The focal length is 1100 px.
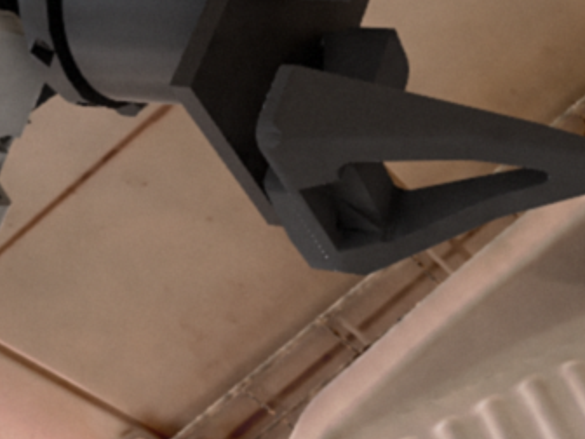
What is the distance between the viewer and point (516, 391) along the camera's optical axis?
567 mm

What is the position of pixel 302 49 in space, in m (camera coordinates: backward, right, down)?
(-0.310, 0.003, -0.048)

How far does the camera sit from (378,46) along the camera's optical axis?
309 millimetres

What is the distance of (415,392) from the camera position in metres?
0.573

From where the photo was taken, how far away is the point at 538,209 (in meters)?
0.562

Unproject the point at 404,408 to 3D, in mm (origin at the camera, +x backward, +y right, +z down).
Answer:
(-574, 59, 99)

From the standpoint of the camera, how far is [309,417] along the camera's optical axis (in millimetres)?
580

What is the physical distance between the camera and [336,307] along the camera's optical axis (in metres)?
0.662

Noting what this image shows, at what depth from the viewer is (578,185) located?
0.251 meters

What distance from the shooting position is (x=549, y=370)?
572 millimetres

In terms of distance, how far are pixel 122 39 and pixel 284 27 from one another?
0.044 metres

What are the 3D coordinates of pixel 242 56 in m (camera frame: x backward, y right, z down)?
(-0.282, -0.012, -0.041)

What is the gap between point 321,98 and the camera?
0.246 meters
